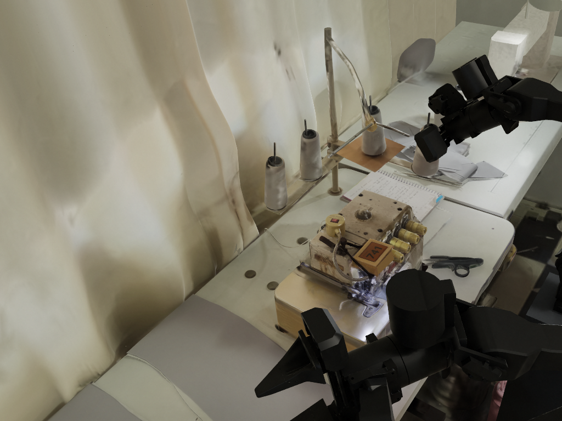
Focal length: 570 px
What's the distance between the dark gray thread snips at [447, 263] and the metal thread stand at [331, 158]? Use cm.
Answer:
37
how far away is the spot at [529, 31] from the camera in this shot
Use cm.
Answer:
164
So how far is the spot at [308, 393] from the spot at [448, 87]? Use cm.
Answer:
64
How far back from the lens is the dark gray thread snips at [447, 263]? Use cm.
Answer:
123
